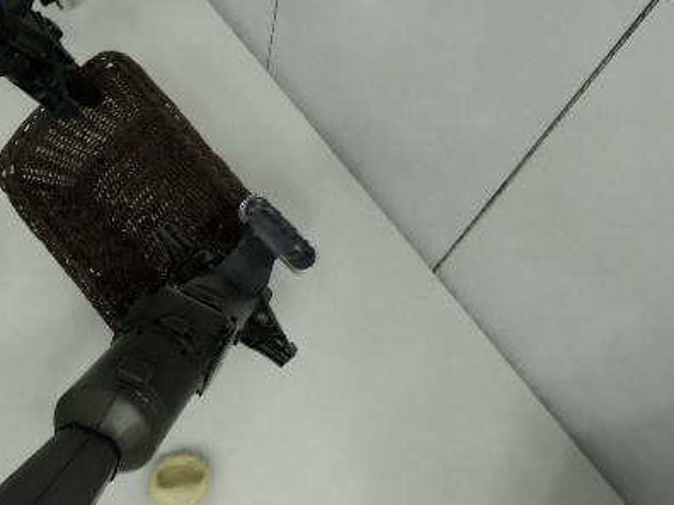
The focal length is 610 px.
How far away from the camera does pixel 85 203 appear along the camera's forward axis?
721mm

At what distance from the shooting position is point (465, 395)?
2.449 feet

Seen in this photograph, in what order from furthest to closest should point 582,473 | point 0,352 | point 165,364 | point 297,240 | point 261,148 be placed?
point 261,148 > point 582,473 > point 0,352 > point 297,240 > point 165,364

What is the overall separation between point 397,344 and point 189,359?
435 mm

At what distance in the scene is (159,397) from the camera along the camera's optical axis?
1.060 feet

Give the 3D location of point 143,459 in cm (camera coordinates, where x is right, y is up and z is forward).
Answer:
(-10.1, -10.8, 31.6)

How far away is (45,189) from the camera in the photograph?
684 mm

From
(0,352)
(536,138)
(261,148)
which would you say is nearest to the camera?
(536,138)

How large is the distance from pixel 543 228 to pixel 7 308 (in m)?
0.59

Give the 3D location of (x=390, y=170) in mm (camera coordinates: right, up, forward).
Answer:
(71, 107, 801)

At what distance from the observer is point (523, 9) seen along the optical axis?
0.53m

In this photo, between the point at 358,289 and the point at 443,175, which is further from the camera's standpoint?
the point at 358,289

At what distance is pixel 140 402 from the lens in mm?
311

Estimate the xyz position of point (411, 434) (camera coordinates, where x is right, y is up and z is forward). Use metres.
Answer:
(0.087, -0.215, 0.710)

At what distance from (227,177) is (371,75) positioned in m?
0.24

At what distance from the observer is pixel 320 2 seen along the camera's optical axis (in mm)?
749

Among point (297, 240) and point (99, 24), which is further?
point (99, 24)

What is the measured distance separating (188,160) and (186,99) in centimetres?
18.1

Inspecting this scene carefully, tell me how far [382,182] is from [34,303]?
45.2 centimetres

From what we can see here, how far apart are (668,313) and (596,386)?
0.16m

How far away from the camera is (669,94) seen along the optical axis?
460 mm

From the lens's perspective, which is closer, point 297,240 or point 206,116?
point 297,240

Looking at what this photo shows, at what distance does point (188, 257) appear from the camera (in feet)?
1.77
